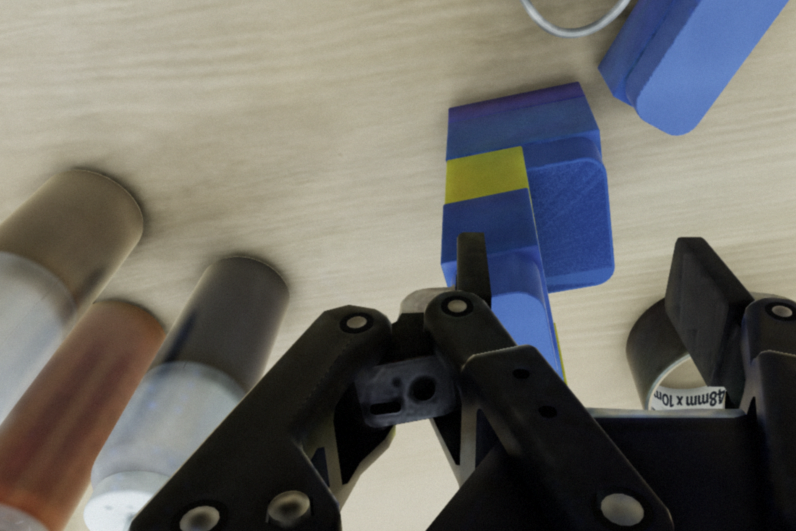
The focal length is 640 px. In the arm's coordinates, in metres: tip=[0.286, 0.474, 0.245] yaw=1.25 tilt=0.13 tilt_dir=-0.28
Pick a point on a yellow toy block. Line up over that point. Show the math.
Yellow toy block: at (467, 175)
Where the gripper would land: (526, 75)
Error right in the image ≈ -0.028 m
Error up in the image ≈ -0.015 m
Image right, in the arm's axes = (cos(yaw), sin(yaw)) = (cos(1.25), sin(1.25)) = (0.315, 0.949)
Image up, in the arm's axes = (-sin(yaw), cos(yaw)) = (-0.949, 0.315)
Move = error right * image right + error up * image up = -0.028 * (0.315, 0.949) + (-0.015) * (-0.949, 0.315) = (0.005, -0.031) m
Target = tip + move = (0.286, 0.474) + (0.005, -0.031) = (0.291, 0.443) m
Distance to move = sqrt(0.005^2 + (-0.031)^2) = 0.031 m
Already lined up (within 0.02 m)? 0.031 >= 0.02, so no
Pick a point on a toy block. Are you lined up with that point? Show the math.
Toy block: at (462, 110)
Where the gripper would land: (526, 75)
Error right in the image ≈ -0.029 m
Error up in the image ≈ -0.015 m
Image right, in the arm's axes = (cos(yaw), sin(yaw)) = (cos(1.25), sin(1.25)) = (0.315, 0.949)
Image up, in the arm's axes = (-sin(yaw), cos(yaw)) = (-0.949, 0.315)
Move = error right * image right + error up * image up = -0.029 * (0.315, 0.949) + (-0.015) * (-0.949, 0.315) = (0.005, -0.032) m
Target = tip + move = (0.286, 0.474) + (0.005, -0.032) = (0.291, 0.442) m
Distance to move = sqrt(0.005^2 + (-0.032)^2) = 0.032 m
Lined up (within 0.02 m)? 0.032 >= 0.02, so no
